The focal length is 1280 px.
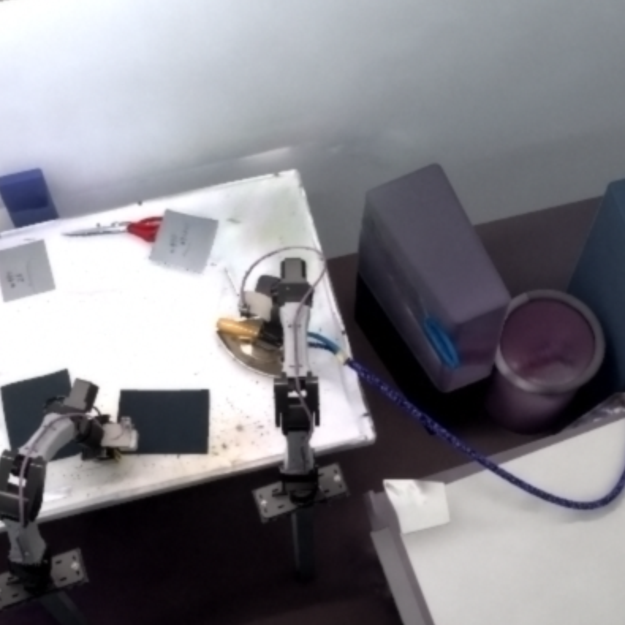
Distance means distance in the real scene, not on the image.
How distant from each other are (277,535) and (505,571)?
90.9 cm

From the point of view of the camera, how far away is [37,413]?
3034 millimetres

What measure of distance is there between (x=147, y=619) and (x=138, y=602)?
56 millimetres

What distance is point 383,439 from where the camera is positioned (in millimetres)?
3830

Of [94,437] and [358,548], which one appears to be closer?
[94,437]

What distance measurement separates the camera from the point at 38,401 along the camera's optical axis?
9.996 ft

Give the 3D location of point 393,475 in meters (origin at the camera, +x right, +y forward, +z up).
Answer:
(0.235, 3.784, -0.475)

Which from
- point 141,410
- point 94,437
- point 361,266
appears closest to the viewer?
point 94,437

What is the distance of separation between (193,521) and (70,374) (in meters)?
0.828

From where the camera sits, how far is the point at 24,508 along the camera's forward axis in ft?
8.316

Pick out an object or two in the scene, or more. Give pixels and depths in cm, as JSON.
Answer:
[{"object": "gray card", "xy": [30, 279], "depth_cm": 318.2}]

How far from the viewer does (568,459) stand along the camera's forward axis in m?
3.092

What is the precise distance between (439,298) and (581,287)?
745 millimetres

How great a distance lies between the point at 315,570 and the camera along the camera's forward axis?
3671mm

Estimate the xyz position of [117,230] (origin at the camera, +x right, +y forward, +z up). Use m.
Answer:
(-0.492, 3.228, 0.208)

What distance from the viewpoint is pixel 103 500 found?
2.953m

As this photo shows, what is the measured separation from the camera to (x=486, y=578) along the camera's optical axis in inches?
117.19

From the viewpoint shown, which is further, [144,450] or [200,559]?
[200,559]
